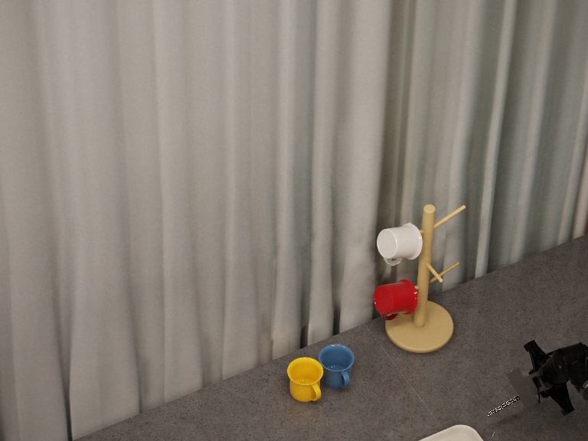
How far from the camera would you say the blue mug at (337,354) is? Round it.
15 feet
How far from the camera would you say point (68,46) is? Round it.
12 feet
How far from the camera would you say the yellow mug at (305,376) is? Round it.
15 feet
How far from the camera would you say the white mug at (408,238) is? Round it.
14 feet
How far from the camera would you say the wooden mug tree at (413,330) is? Round it.
15 feet
How far from the camera would you say the red mug at (396,302) is? Round it.
14 feet
Of point (253,120) and point (535,269), is the latter farther from the camera?
Yes
From where this photo was taken, how far away is point (187,21)? Round it.
12 feet
